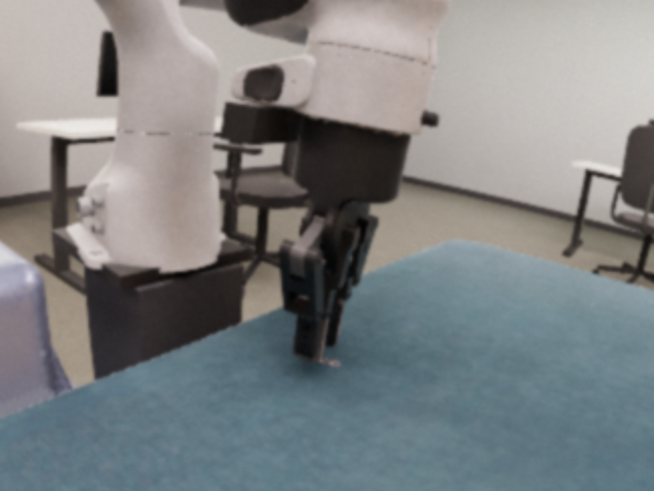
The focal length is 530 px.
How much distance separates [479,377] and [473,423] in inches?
2.72

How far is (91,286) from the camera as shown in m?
0.59

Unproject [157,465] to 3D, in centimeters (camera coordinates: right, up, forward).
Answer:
(-9.7, -12.0, 26.6)

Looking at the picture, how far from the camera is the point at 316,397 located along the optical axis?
0.35 m

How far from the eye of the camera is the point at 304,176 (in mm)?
337

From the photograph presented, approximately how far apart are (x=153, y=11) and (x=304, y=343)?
344mm

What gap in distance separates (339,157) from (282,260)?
72 millimetres

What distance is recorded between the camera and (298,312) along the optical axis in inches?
13.69

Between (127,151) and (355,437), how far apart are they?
0.37 metres

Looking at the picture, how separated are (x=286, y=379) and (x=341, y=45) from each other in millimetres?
231

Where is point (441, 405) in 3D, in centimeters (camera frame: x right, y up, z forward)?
(8.0, -11.3, 35.3)

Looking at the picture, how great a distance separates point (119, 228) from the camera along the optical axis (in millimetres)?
520

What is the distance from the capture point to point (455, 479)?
0.28m

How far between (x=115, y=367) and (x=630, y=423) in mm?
538

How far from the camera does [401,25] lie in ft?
0.97

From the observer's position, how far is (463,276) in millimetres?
641

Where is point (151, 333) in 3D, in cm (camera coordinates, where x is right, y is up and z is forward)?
(-18.4, -8.9, 52.7)

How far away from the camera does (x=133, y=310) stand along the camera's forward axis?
0.52 meters
